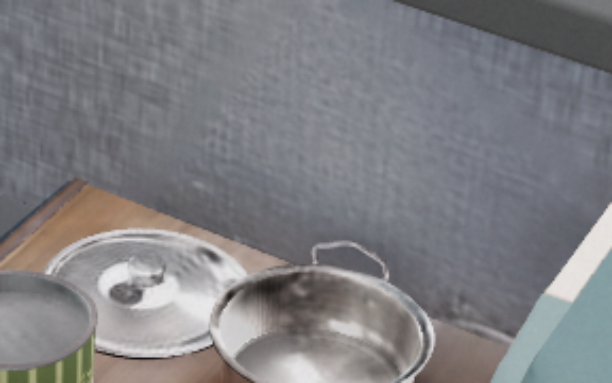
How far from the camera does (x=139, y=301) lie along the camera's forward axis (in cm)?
98.1

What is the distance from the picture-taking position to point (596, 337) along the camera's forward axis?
74.2 cm

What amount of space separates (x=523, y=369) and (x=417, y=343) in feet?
0.714

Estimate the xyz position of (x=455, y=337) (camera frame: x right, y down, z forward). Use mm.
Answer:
(66, 64, 989)

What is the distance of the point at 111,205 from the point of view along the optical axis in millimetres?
1055

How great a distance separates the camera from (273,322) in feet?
3.206

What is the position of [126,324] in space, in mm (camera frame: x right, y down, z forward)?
(-77, 57, 970)

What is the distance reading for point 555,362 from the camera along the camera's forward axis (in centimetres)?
73.1

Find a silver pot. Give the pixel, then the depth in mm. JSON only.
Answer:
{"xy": [311, 337], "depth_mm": 980}

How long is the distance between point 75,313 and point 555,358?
25.1 centimetres

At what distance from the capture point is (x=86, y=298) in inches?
35.66

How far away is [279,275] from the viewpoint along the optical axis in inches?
38.06

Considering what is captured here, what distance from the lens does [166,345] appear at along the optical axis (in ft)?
3.165
